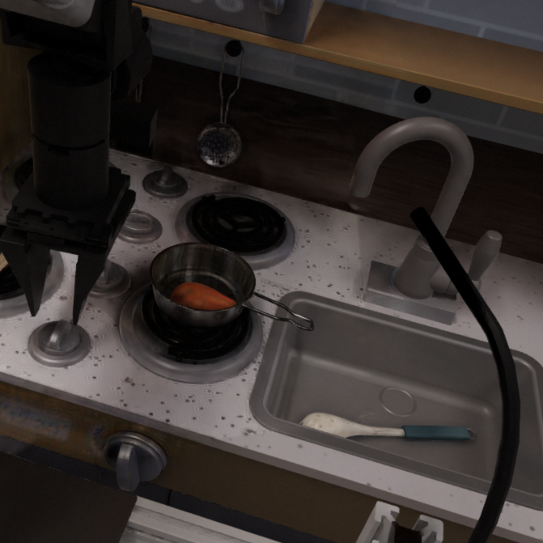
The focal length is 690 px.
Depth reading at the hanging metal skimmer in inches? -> ~32.2 inches.
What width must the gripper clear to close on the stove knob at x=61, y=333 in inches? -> ~1.4 inches.
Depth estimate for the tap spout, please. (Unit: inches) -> ~25.0 inches.
